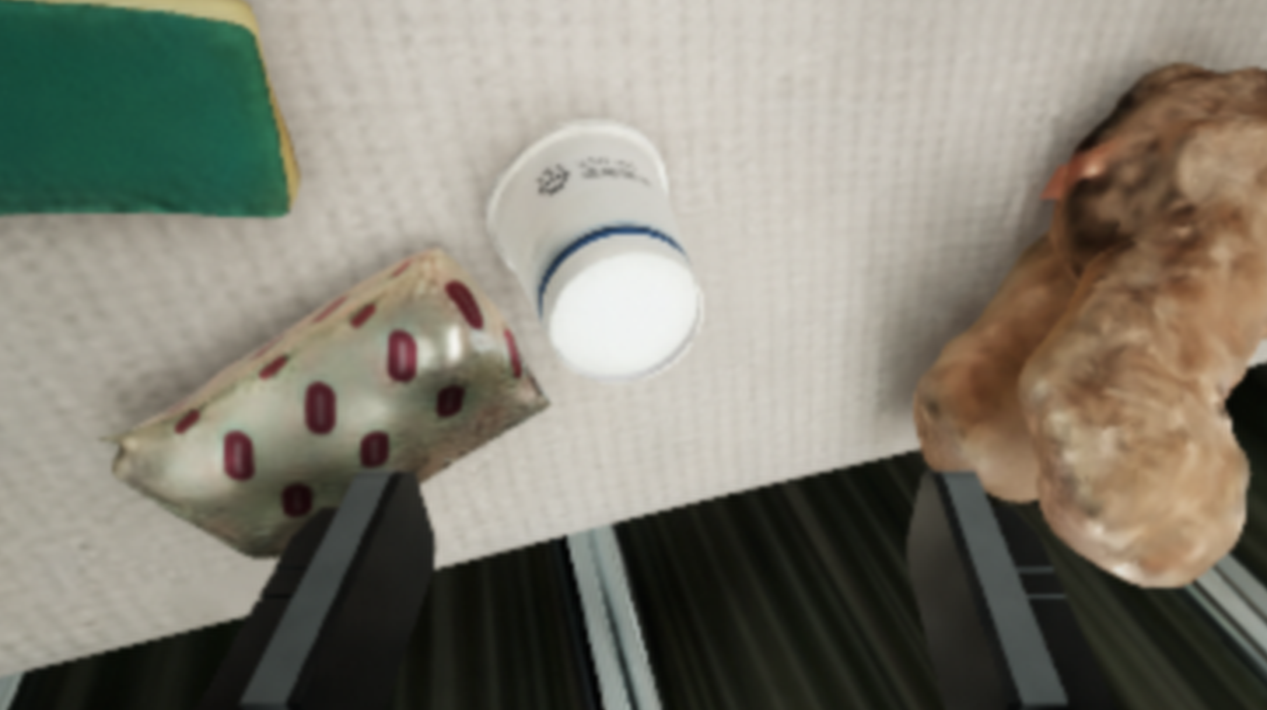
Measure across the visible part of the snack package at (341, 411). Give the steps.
True size ≈ 15.0 cm
Endpoints: (172, 513), (503, 315)
Size in pixels = √((503 - 172)² + (513 - 315)²) = 386 px
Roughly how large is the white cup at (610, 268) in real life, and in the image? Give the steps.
True size ≈ 10.3 cm
Endpoints: (544, 137), (661, 370)
Size in pixels = √((661 - 544)² + (370 - 137)²) = 261 px
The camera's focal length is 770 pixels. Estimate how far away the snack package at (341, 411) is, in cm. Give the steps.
Depth = focal length × true size / size in pixels = 770 × 15.0 / 386 = 29.9 cm
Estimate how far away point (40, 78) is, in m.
0.22
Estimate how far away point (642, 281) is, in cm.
25.7
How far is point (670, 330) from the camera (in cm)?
27.2
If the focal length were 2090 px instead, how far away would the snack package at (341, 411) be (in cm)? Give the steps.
Depth = focal length × true size / size in pixels = 2090 × 15.0 / 386 = 81.2 cm
